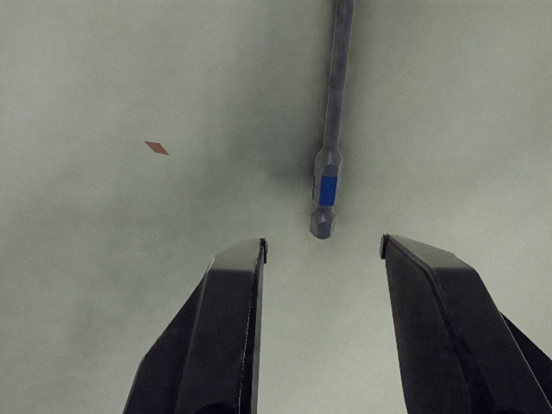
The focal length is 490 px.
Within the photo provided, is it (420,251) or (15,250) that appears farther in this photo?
(15,250)

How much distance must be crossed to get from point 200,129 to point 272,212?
0.03m

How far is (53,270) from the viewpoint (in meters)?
0.15

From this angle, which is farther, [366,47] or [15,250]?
[15,250]

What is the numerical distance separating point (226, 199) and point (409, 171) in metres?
0.05

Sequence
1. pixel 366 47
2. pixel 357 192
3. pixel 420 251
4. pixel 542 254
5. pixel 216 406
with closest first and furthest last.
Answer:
pixel 216 406
pixel 420 251
pixel 366 47
pixel 357 192
pixel 542 254

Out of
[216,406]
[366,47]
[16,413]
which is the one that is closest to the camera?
[216,406]

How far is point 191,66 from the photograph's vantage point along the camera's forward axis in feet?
0.36

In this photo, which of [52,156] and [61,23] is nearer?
[61,23]

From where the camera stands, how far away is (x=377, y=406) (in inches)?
8.58

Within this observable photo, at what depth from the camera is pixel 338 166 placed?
0.12 metres

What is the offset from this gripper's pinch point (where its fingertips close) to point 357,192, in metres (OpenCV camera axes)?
(0.013, -0.012, 0.030)

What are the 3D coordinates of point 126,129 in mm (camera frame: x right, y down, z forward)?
(-37, -19, 119)

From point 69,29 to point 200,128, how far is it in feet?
0.12

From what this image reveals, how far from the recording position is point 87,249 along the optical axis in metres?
0.14

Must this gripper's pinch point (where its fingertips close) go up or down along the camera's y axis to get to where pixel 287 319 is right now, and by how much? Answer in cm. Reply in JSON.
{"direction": "down", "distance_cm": 3.1}

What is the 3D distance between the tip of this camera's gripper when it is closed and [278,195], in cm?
3.3

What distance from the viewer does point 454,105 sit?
119 mm

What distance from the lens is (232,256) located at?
85 mm

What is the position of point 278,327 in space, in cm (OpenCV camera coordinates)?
(0.1, 4.3, 17.5)

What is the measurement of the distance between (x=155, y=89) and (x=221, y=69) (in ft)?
0.05

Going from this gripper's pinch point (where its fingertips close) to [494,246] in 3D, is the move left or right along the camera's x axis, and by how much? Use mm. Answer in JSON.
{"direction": "right", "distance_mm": 58}

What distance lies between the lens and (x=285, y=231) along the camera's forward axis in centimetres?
14.4

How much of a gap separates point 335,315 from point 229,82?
0.10 m

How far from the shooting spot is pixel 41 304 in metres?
0.16

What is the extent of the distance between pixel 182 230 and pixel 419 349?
3.29 inches

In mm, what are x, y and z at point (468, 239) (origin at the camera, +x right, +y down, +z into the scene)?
(59, 10, 150)
